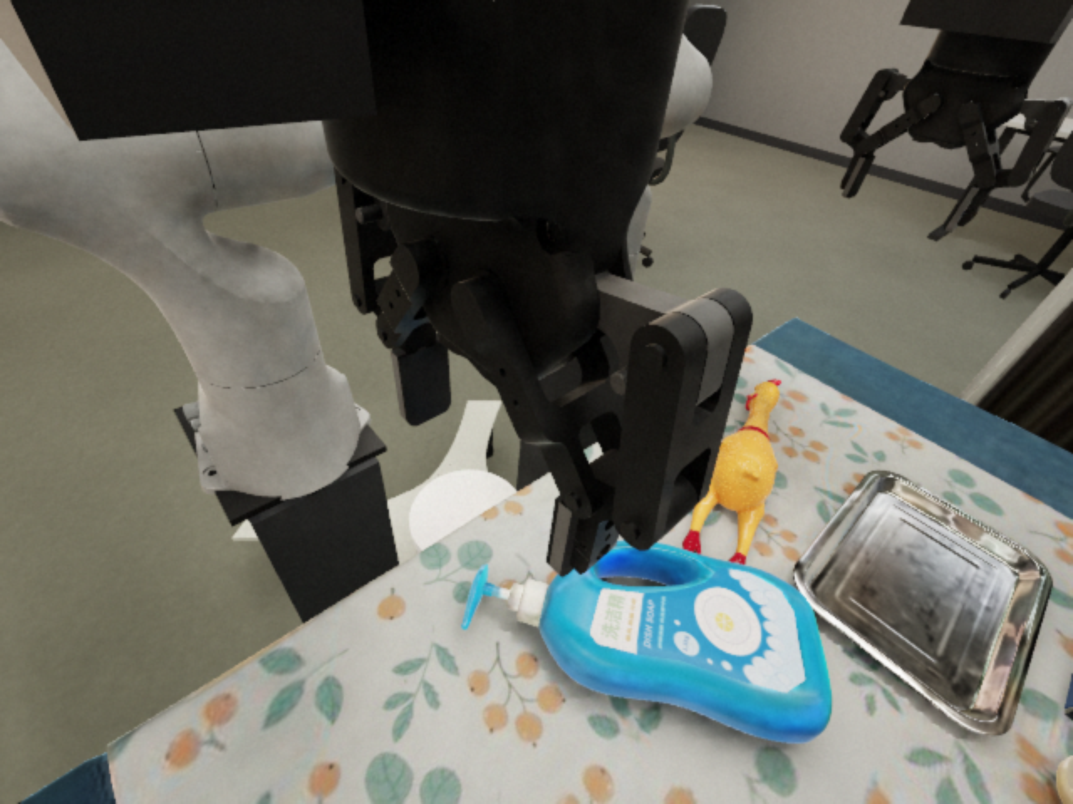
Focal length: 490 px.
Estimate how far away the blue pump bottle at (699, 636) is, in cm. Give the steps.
True span ≈ 22.0 cm
Endpoints: (546, 593), (827, 672)
Span in pixels = √((827 − 546)² + (672 − 593)²) = 292 px
Distance = focal length × true span ÷ span in pixels = 490 × 22.0 ÷ 292 = 36.9 cm
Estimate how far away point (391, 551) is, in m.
0.684
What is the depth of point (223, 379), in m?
0.422
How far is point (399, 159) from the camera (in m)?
0.085
